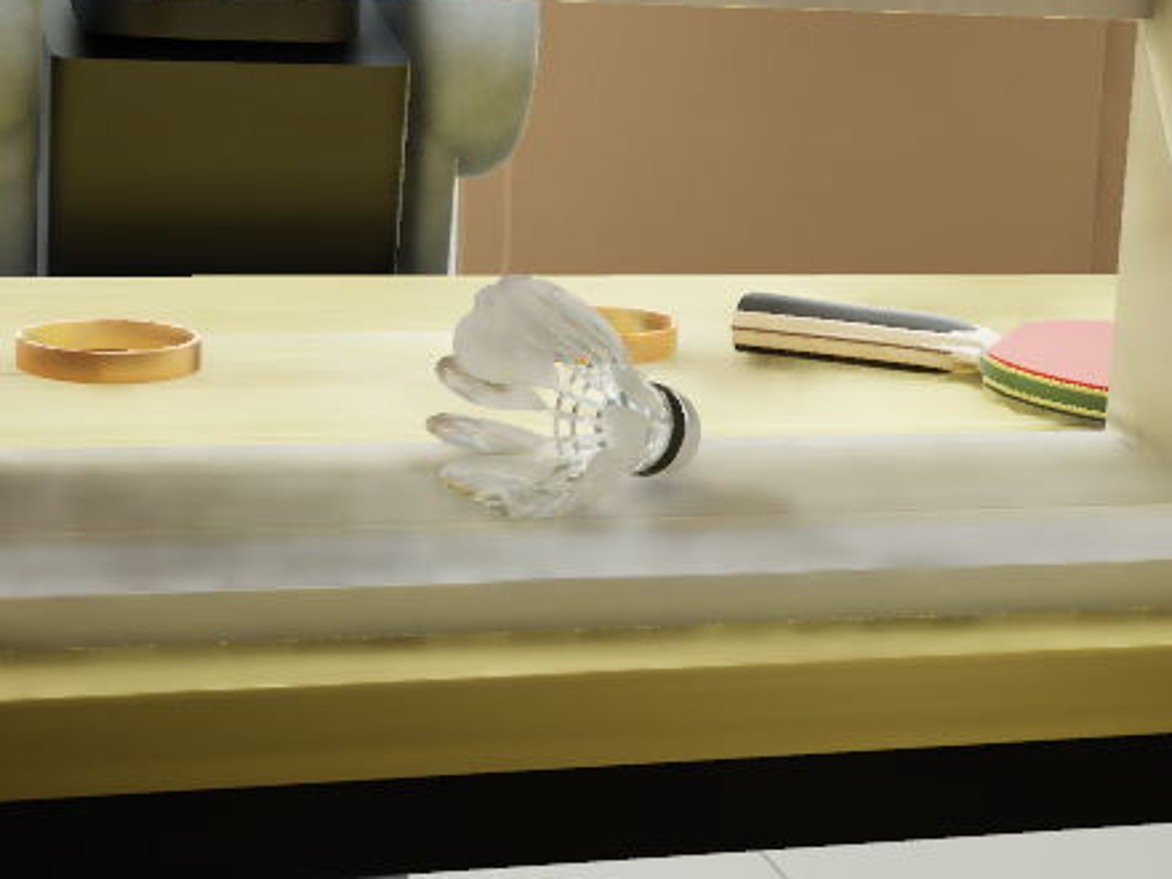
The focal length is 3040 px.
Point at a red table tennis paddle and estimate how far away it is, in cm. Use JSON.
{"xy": [1064, 347], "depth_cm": 113.0}
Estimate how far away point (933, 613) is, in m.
0.798
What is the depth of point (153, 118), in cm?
130.9
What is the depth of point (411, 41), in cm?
135.0
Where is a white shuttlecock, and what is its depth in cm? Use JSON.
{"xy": [651, 419], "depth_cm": 85.0}
